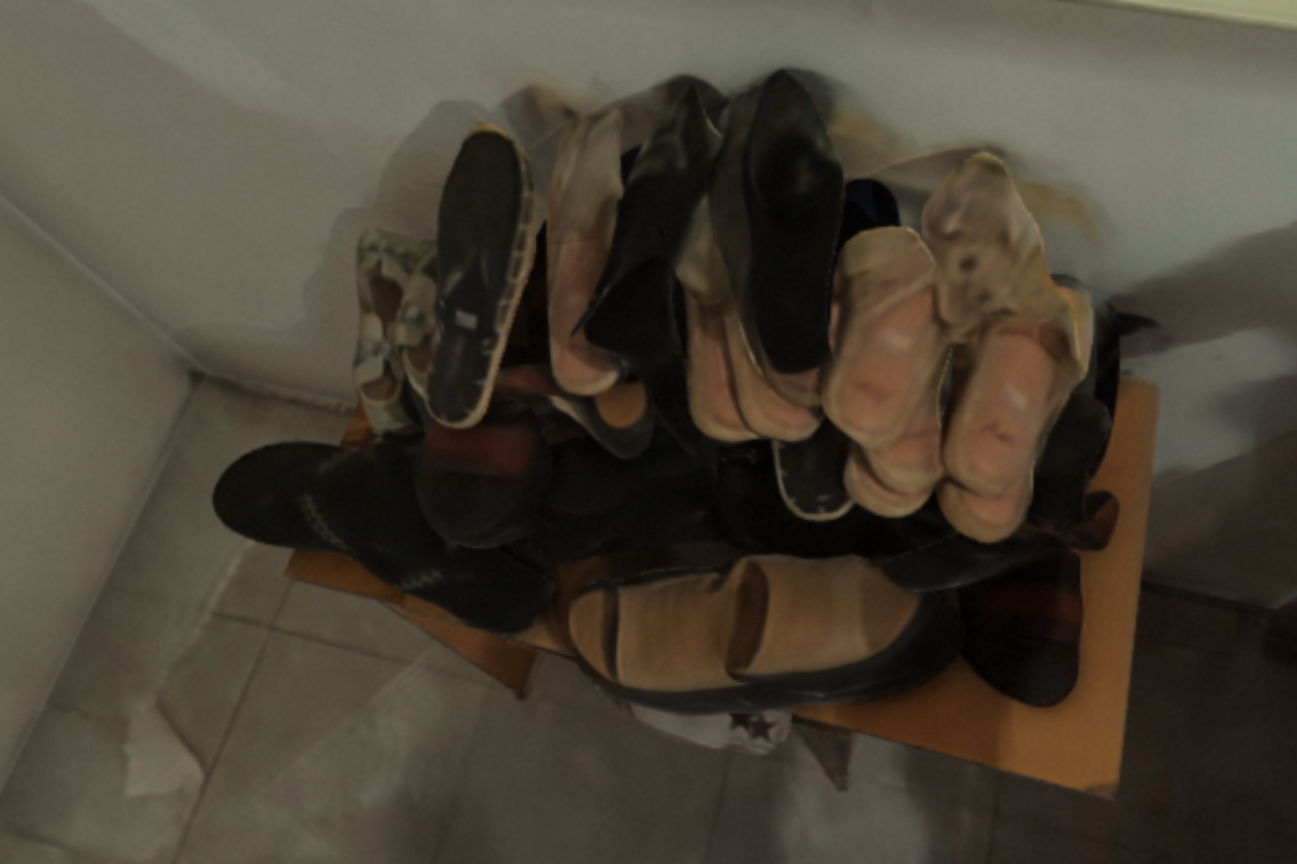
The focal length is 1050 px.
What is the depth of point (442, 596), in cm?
99.1
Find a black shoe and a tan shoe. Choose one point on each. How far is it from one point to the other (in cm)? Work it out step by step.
Black shoe: pixel (506, 231), depth: about 83.5 cm
Tan shoe: pixel (827, 625), depth: about 85.4 cm
Offset across the image: about 41.1 cm
Depth offset = 85.4 - 83.5 = 1.9 cm
Distance = sqrt(offset across the image^2 + depth offset^2) = sqrt(41.1^2 + 1.9^2) = 41.1 cm
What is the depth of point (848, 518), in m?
0.865
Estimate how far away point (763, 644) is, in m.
0.852
